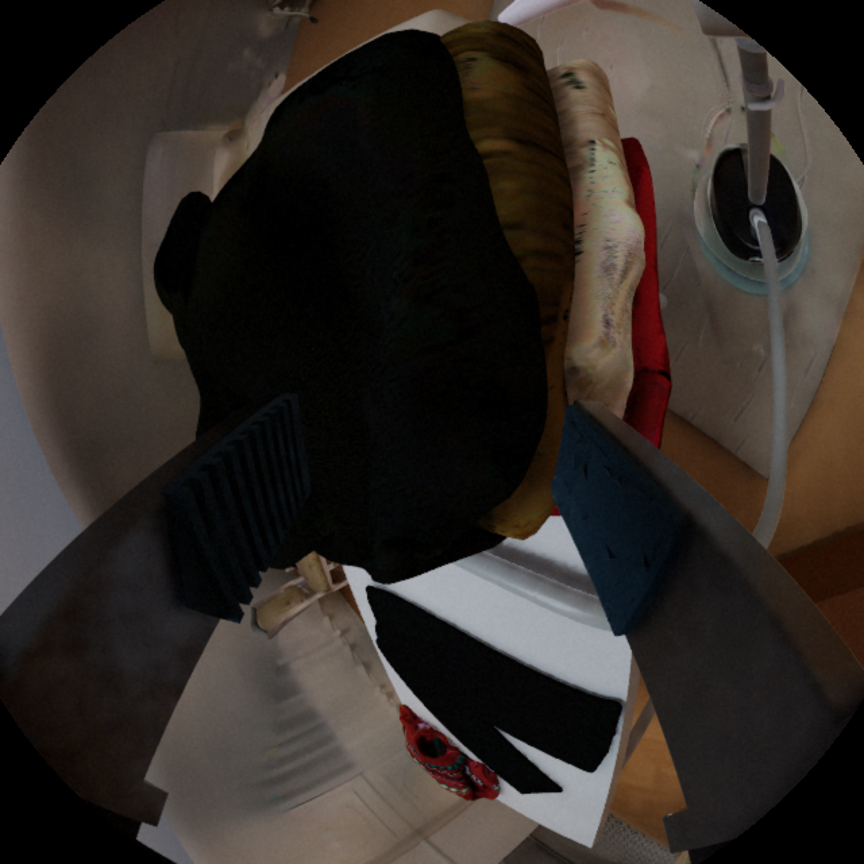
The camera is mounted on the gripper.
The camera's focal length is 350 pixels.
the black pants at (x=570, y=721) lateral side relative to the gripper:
right
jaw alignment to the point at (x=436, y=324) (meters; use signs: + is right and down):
[0.002, -0.024]
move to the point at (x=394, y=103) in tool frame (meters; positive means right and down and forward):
[-0.010, -0.090, 0.029]
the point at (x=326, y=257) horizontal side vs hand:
left
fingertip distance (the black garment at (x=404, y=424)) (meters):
0.023
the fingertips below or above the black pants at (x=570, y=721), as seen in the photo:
above
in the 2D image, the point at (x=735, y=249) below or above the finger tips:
above
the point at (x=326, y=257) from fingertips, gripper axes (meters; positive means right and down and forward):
[-0.044, -0.049, 0.077]
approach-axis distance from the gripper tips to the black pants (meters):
0.067
